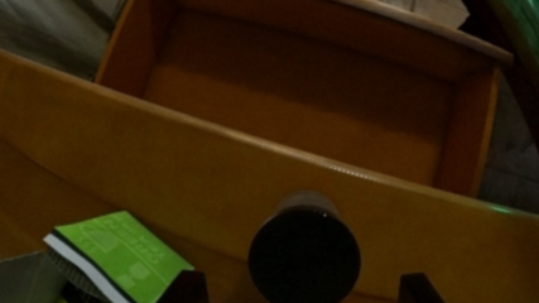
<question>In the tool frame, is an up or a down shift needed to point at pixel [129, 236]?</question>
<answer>down</answer>
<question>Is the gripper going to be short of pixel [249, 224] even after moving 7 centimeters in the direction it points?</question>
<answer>yep</answer>
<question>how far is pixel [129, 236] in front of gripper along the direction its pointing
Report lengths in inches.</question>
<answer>~3.1 inches</answer>
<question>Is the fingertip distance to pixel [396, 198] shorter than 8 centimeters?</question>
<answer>nope</answer>
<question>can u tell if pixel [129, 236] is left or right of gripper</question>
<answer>left</answer>
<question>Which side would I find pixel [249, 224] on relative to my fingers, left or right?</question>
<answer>left</answer>
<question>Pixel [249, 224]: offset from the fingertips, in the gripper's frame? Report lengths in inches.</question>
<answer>1.5 inches left, then 0.7 inches down, then 4.5 inches forward</answer>
